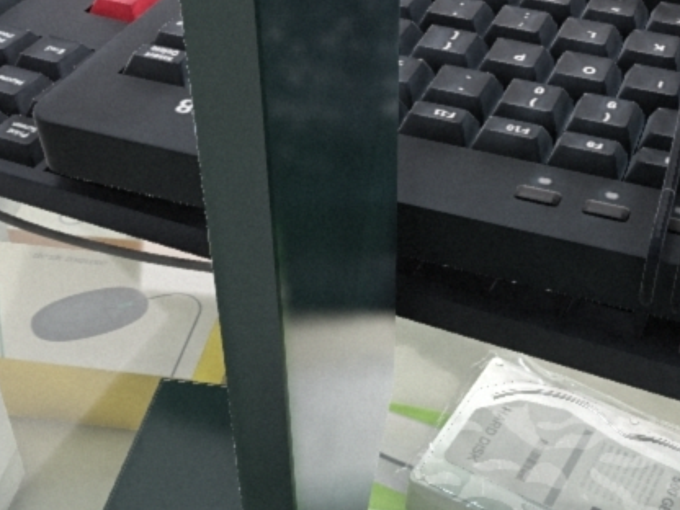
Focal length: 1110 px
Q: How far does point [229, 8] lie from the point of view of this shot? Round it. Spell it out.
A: eleven centimetres
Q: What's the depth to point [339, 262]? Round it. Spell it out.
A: eighteen centimetres
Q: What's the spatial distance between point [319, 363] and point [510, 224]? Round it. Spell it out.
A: nine centimetres
